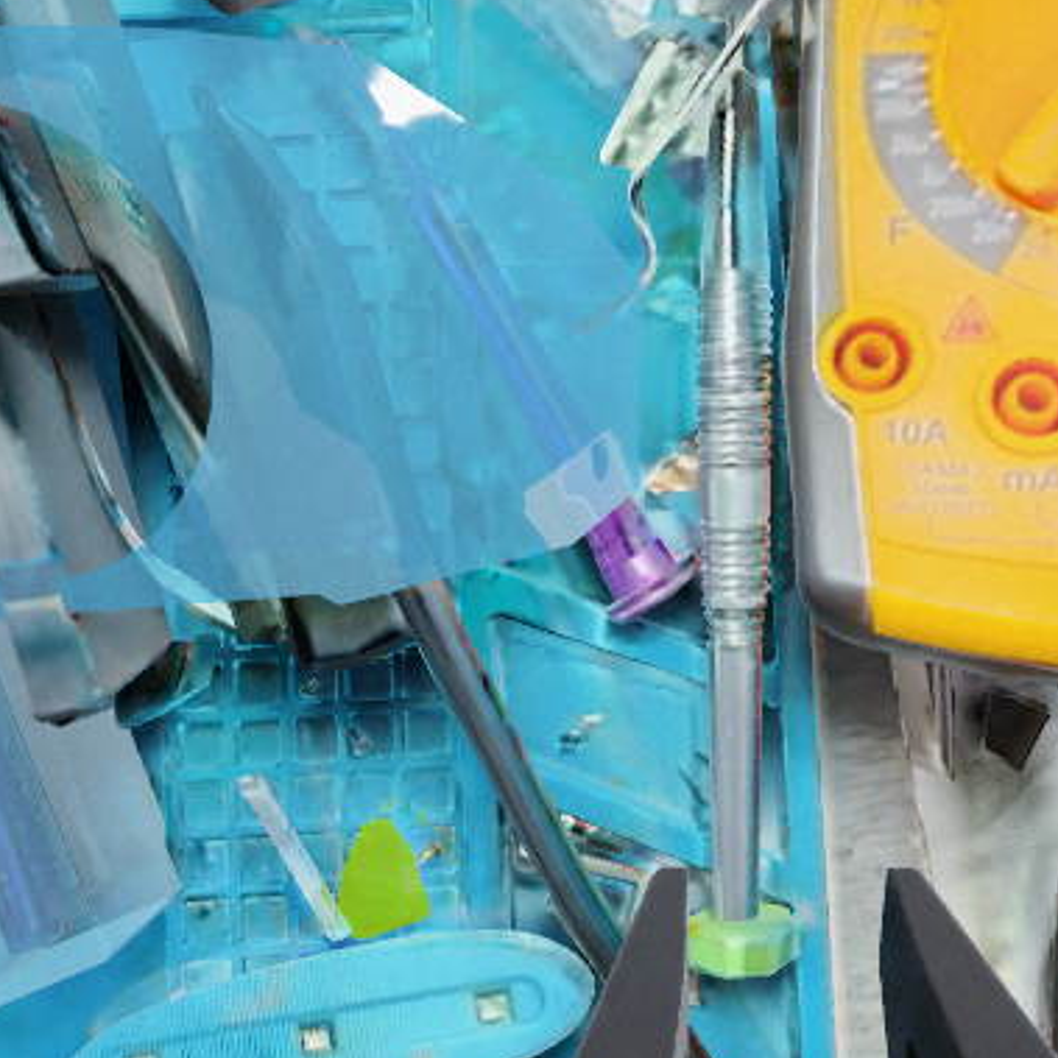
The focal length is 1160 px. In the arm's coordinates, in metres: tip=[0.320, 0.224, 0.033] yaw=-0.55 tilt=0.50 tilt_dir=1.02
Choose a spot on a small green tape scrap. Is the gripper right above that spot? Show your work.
Small green tape scrap: pixel (392, 872)
Spot straight below the gripper: (758, 770)
Gap right in the picture ≈ -0.052 m
Gap up in the picture ≈ -0.012 m
Picture right, in the arm's axes = (cos(yaw), sin(yaw)) = (cos(-0.55), sin(-0.55)) = (0.853, -0.523)
Picture up, in the arm's axes = (-sin(yaw), cos(yaw)) = (0.523, 0.853)
Move = gap right × picture right + gap up × picture up = -0.052 × (0.853, -0.523) + (-0.012) × (0.523, 0.853) = (-0.051, 0.017) m
New position = tip + move = (0.320, 0.224) + (-0.051, 0.017) = (0.269, 0.241) m
Distance to move = √((-0.051)² + 0.017²) = 0.054 m
Lined up (within 0.02 m)? 0.054 ≥ 0.02, so no
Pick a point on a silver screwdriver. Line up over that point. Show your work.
Silver screwdriver: pixel (727, 389)
Spot straight below the gripper: (758, 770)
Gap right in the picture ≈ -0.005 m
Gap up in the picture ≈ 0.056 m
Picture right, in the arm's axes = (cos(yaw), sin(yaw)) = (cos(-0.55), sin(-0.55)) = (0.853, -0.523)
Picture up, in the arm's axes = (-sin(yaw), cos(yaw)) = (0.523, 0.853)
Move = gap right × picture right + gap up × picture up = -0.005 × (0.853, -0.523) + 0.056 × (0.523, 0.853) = (0.025, 0.050) m
New position = tip + move = (0.320, 0.224) + (0.025, 0.050) = (0.345, 0.274) m
Distance to move = √(0.025² + 0.050²) = 0.056 m
Lined up already (within 0.02 m)? 0.056 ≥ 0.02, so no
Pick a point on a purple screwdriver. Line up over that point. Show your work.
Purple screwdriver: pixel (640, 545)
Spot straight below the gripper: (758, 770)
Gap right in the picture ≈ -0.016 m
Gap up in the picture ≈ 0.034 m
Picture right, in the arm's axes = (cos(yaw), sin(yaw)) = (cos(-0.55), sin(-0.55)) = (0.853, -0.523)
Picture up, in the arm's axes = (-sin(yaw), cos(yaw)) = (0.523, 0.853)
Move = gap right × picture right + gap up × picture up = -0.016 × (0.853, -0.523) + 0.034 × (0.523, 0.853) = (0.004, 0.037) m
New position = tip + move = (0.320, 0.224) + (0.004, 0.037) = (0.324, 0.261) m
Distance to move = √(0.004² + 0.037²) = 0.037 m
Lined up already (within 0.02 m)? 0.037 ≥ 0.02, so no
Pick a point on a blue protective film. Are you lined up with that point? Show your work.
Blue protective film: pixel (358, 456)
Spot straight below the gripper: (758, 770)
Gap right in the picture ≈ -0.048 m
Gap up in the picture ≈ 0.047 m
Picture right, in the arm's axes = (cos(yaw), sin(yaw)) = (cos(-0.55), sin(-0.55)) = (0.853, -0.523)
Picture up, in the arm's axes = (-sin(yaw), cos(yaw)) = (0.523, 0.853)
Move = gap right × picture right + gap up × picture up = -0.048 × (0.853, -0.523) + 0.047 × (0.523, 0.853) = (-0.016, 0.065) m
New position = tip + move = (0.320, 0.224) + (-0.016, 0.065) = (0.304, 0.289) m
Distance to move = √((-0.016)² + 0.065²) = 0.067 m
Lined up (within 0.02 m)? 0.067 ≥ 0.02, so no
